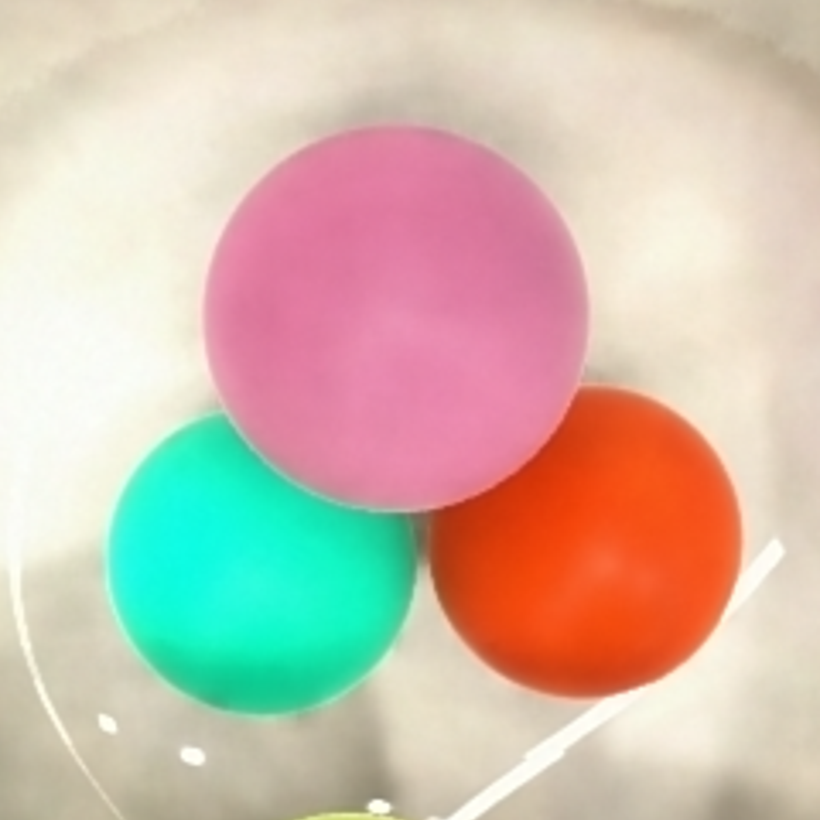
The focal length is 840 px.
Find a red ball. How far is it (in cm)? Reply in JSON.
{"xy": [579, 524], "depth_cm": 8.4}
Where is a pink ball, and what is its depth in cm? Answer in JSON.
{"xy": [411, 261], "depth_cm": 6.7}
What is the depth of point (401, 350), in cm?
6.7
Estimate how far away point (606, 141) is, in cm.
9.0
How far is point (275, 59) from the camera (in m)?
0.080
